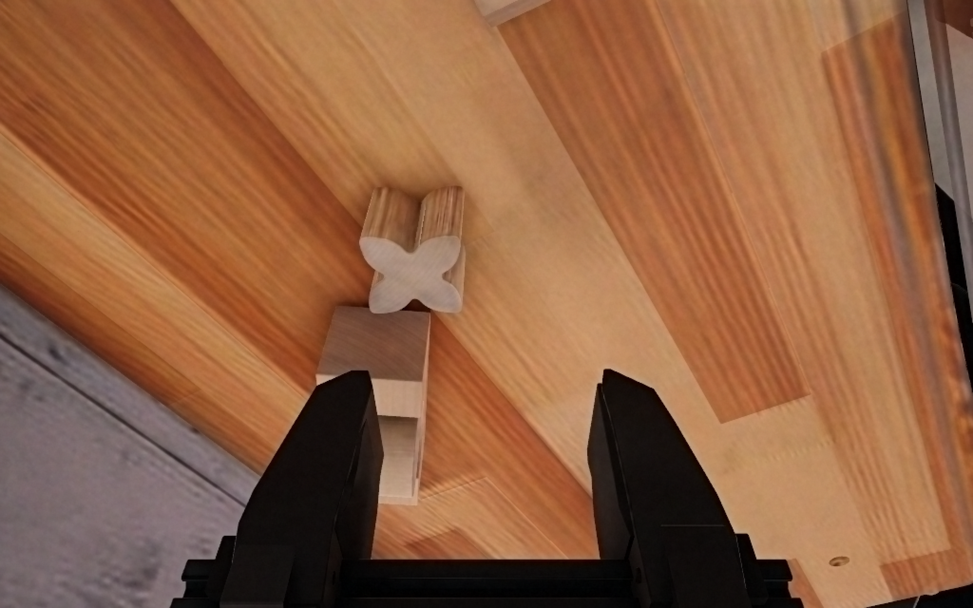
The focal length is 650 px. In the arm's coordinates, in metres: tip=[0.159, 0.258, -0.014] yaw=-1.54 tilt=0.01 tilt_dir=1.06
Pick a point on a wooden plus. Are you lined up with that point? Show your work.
Wooden plus: at (395, 231)
Where the gripper would land: (489, 247)
Gap right in the image ~ -0.022 m
Gap up in the image ~ 0.019 m
Image right, in the arm's axes = (cos(yaw), sin(yaw)) = (cos(-1.54), sin(-1.54)) = (0.031, -1.000)
Image up, in the arm's axes = (-sin(yaw), cos(yaw)) = (1.000, 0.031)
Move = gap right * image right + gap up * image up = -0.022 * (0.031, -1.000) + 0.019 * (1.000, 0.031) = (0.018, 0.023) m
Goal = tip + move = (0.159, 0.258) + (0.018, 0.023) = (0.177, 0.281) m
Distance to move = sqrt(0.018**2 + 0.023**2) = 0.029 m
Lined up (within 0.02 m)? 0.029 >= 0.02, so no
